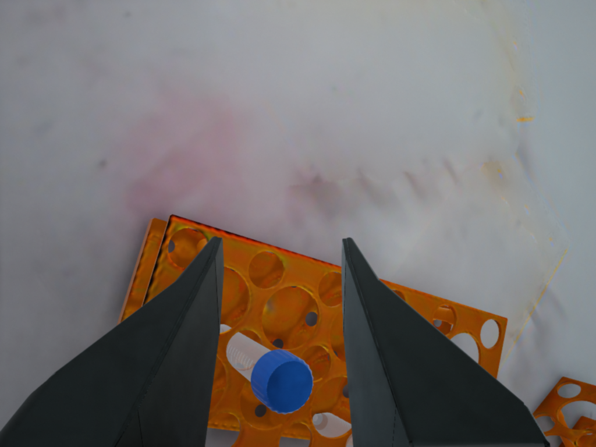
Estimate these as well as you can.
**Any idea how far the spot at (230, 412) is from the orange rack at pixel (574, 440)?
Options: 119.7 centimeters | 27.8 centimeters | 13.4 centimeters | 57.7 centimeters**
27.8 centimeters

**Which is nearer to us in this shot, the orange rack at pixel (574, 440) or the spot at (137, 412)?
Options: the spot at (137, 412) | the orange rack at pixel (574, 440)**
the spot at (137, 412)

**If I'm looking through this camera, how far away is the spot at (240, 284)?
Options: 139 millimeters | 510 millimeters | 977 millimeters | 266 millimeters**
266 millimeters

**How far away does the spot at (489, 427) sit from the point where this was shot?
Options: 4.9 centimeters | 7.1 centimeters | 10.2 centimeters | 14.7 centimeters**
7.1 centimeters

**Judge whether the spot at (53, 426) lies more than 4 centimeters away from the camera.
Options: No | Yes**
Yes

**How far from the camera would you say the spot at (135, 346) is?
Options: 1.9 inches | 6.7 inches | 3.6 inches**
3.6 inches

